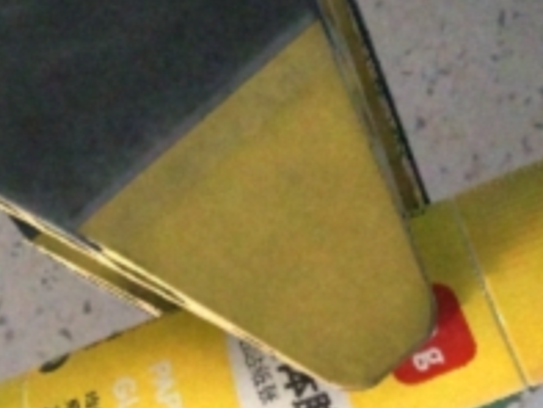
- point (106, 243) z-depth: 19cm
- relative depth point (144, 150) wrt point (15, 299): -21cm
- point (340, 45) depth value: 20cm
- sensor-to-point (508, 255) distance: 20cm
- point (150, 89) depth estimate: 19cm
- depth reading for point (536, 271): 20cm
